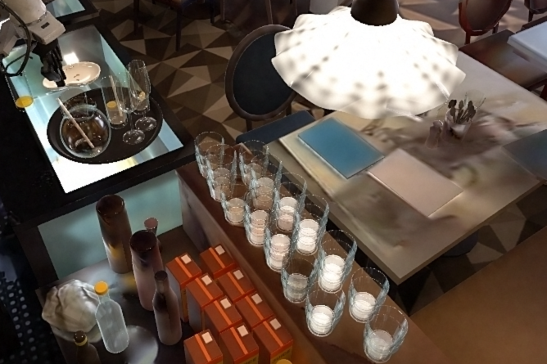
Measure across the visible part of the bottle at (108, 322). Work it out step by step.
Physical size ≈ 6.3 cm
Edges: (99, 326), (123, 318)
Apparent size = sqrt((123 - 99)^2 + (326 - 318)^2) = 25 px
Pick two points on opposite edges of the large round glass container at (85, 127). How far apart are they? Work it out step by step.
Physical size ≈ 17.7 cm
Edges: (85, 96), (85, 157)
Apparent size = 157 - 96 = 61 px
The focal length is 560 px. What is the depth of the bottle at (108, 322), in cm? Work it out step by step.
Depth = focal length * physical size / apparent size = 560 * 6.3 / 25 = 141.1 cm
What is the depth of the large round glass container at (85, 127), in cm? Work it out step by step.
Depth = focal length * physical size / apparent size = 560 * 17.7 / 61 = 162.5 cm
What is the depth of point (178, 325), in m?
1.494
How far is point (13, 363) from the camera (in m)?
2.295
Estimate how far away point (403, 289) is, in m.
2.704
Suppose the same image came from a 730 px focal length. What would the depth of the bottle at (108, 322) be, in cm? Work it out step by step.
Depth = focal length * physical size / apparent size = 730 * 6.3 / 25 = 184.0 cm
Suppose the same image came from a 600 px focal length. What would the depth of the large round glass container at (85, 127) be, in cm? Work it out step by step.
Depth = focal length * physical size / apparent size = 600 * 17.7 / 61 = 174.1 cm
